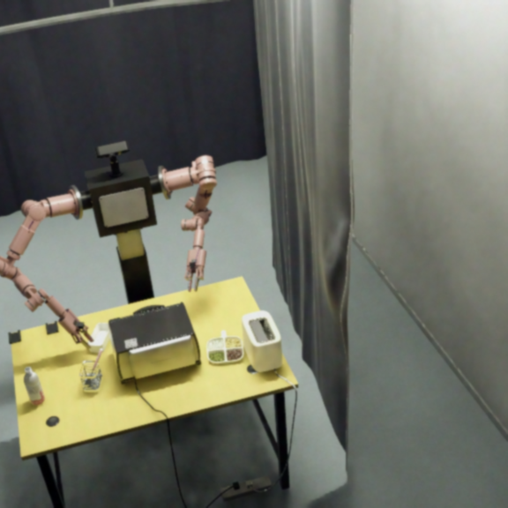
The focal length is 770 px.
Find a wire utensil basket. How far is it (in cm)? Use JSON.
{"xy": [97, 377], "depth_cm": 342.9}
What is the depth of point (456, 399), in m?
4.03
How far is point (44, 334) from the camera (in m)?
3.73
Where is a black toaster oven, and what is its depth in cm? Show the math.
Location: (145, 351)
Edges: (112, 350), (193, 330)
Span in the image = √((193 - 112)² + (350 - 330)²) = 83 px
Real span ≈ 36.0 cm
Distance from the camera = focal length × real span / span in the image = 770 × 36.0 / 83 = 334.0 cm
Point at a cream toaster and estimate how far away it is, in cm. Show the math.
Location: (269, 355)
Edges: (255, 312), (268, 370)
Span in the image = √((268 - 255)² + (370 - 312)²) = 59 px
Real span ≈ 26.4 cm
Distance from the camera = focal length × real span / span in the image = 770 × 26.4 / 59 = 344.5 cm
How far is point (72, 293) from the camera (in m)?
5.19
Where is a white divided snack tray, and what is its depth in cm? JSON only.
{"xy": [226, 349], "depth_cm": 345.9}
